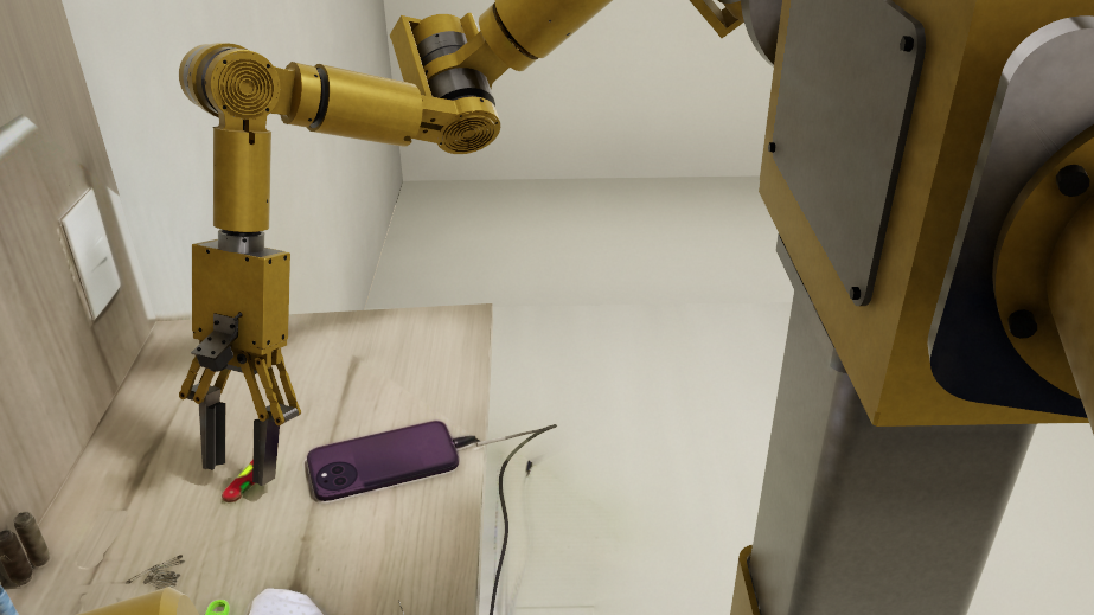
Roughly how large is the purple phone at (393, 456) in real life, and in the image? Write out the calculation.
Actual span ≈ 15.2 cm
Edge pixels: (309, 477), (452, 442)
Span in pixels = √((452 - 309)² + (477 - 442)²) = 147 px
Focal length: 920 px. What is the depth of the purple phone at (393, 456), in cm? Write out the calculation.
Depth = focal length · actual span / span in pixels = 920 · 15.2 / 147 = 95.1 cm
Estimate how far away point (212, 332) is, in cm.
87.3
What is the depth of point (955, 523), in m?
0.657
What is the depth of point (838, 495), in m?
0.641
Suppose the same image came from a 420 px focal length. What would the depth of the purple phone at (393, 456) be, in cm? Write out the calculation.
Depth = focal length · actual span / span in pixels = 420 · 15.2 / 147 = 43.4 cm
